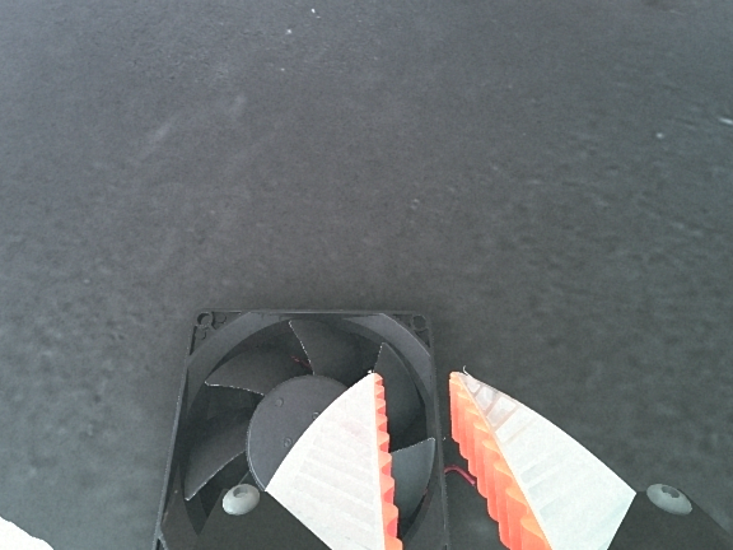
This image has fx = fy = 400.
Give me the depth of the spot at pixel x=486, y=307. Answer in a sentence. The camera is 18.2 cm from the spot at pixel x=486, y=307.
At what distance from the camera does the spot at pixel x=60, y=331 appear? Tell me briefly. Roughly 17.8 cm.
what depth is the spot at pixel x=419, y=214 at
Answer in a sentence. It's about 20.2 cm away.
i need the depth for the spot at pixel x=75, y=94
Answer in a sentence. I'd estimate 24.0 cm.
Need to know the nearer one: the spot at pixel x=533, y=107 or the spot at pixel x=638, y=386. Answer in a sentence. The spot at pixel x=638, y=386 is closer to the camera.
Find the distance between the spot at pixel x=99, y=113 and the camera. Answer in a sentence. I'd say 23.4 cm.
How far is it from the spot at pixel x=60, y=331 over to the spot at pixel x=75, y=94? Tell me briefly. 15.4 cm or so.
